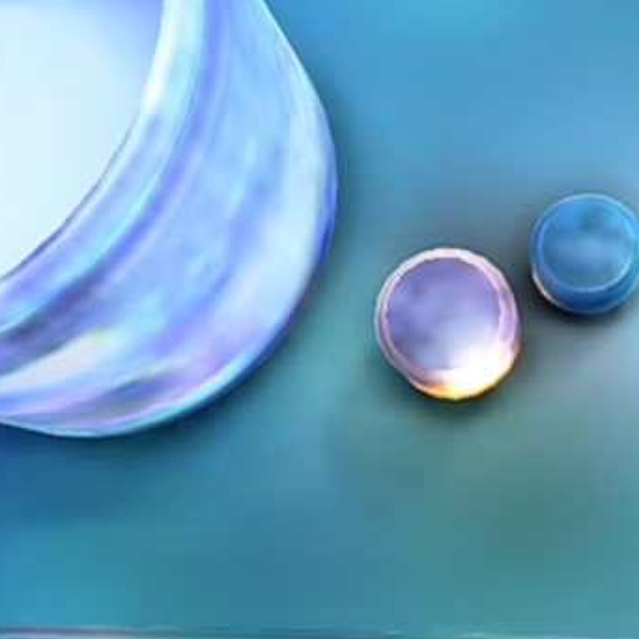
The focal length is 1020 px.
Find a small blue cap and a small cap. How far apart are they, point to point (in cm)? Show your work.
Small blue cap: at (595, 230), depth ≈ 22.7 cm
Small cap: at (449, 339), depth ≈ 21.9 cm
Difference in the image plane ≈ 4.1 cm
Depth difference = 22.7 − 21.9 = 0.8 cm
Total distance = √(difference in the image plane² + depth difference²) = √(4.1² + 0.8²) = 4.2 cm
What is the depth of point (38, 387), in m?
0.19
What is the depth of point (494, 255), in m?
0.24
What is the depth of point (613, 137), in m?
0.24
